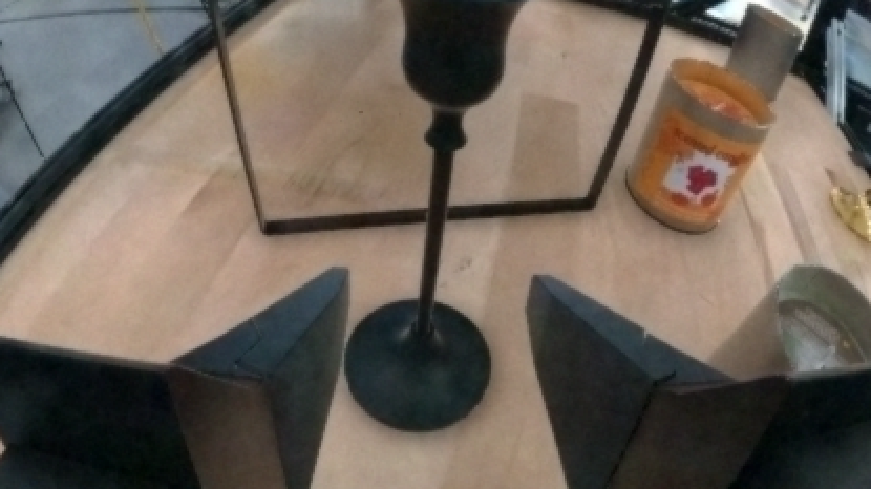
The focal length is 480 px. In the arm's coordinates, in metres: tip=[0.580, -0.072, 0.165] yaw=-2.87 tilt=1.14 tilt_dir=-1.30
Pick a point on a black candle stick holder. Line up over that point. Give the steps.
Black candle stick holder: pixel (445, 351)
Spot straight below the gripper: (413, 440)
Error right in the image ≈ 0.013 m
Error up in the image ≈ 0.035 m
Image right, in the arm's axes = (cos(yaw), sin(yaw)) = (cos(-2.87), sin(-2.87)) = (-0.963, -0.268)
Image up, in the arm's axes = (-sin(yaw), cos(yaw)) = (0.268, -0.963)
Move = error right * image right + error up * image up = 0.013 * (-0.963, -0.268) + 0.035 * (0.268, -0.963) = (-0.003, -0.037) m
Target = tip + move = (0.580, -0.072) + (-0.003, -0.037) = (0.577, -0.109) m
Distance to move = sqrt((-0.003)^2 + (-0.037)^2) = 0.037 m
Lined up before moving (within 0.02 m)? 0.037 >= 0.02, so no
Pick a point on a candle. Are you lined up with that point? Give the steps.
Candle: pixel (735, 353)
Spot straight below the gripper: (413, 440)
Error right in the image ≈ 0.122 m
Error up in the image ≈ 0.007 m
Image right, in the arm's axes = (cos(yaw), sin(yaw)) = (cos(-2.87), sin(-2.87)) = (-0.963, -0.268)
Image up, in the arm's axes = (-sin(yaw), cos(yaw)) = (0.268, -0.963)
Move = error right * image right + error up * image up = 0.122 * (-0.963, -0.268) + 0.007 * (0.268, -0.963) = (-0.116, -0.039) m
Target = tip + move = (0.580, -0.072) + (-0.116, -0.039) = (0.464, -0.111) m
Distance to move = sqrt((-0.116)^2 + (-0.039)^2) = 0.122 m
Lined up (within 0.02 m)? 0.122 >= 0.02, so no
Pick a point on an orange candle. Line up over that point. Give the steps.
Orange candle: pixel (695, 183)
Spot straight below the gripper: (413, 440)
Error right in the image ≈ 0.166 m
Error up in the image ≈ 0.131 m
Image right, in the arm's axes = (cos(yaw), sin(yaw)) = (cos(-2.87), sin(-2.87)) = (-0.963, -0.268)
Image up, in the arm's axes = (-sin(yaw), cos(yaw)) = (0.268, -0.963)
Move = error right * image right + error up * image up = 0.166 * (-0.963, -0.268) + 0.131 * (0.268, -0.963) = (-0.125, -0.171) m
Target = tip + move = (0.580, -0.072) + (-0.125, -0.171) = (0.455, -0.243) m
Distance to move = sqrt((-0.125)^2 + (-0.171)^2) = 0.212 m
Lined up before moving (within 0.02 m)? 0.212 >= 0.02, so no
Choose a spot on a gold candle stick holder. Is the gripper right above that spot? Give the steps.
Gold candle stick holder: pixel (861, 219)
Spot straight below the gripper: (413, 440)
Error right in the image ≈ 0.399 m
Error up in the image ≈ 0.151 m
Image right, in the arm's axes = (cos(yaw), sin(yaw)) = (cos(-2.87), sin(-2.87)) = (-0.963, -0.268)
Image up, in the arm's axes = (-sin(yaw), cos(yaw)) = (0.268, -0.963)
Move = error right * image right + error up * image up = 0.399 * (-0.963, -0.268) + 0.151 * (0.268, -0.963) = (-0.344, -0.252) m
Target = tip + move = (0.580, -0.072) + (-0.344, -0.252) = (0.236, -0.324) m
Distance to move = sqrt((-0.344)^2 + (-0.252)^2) = 0.426 m
Lined up (within 0.02 m)? 0.426 >= 0.02, so no
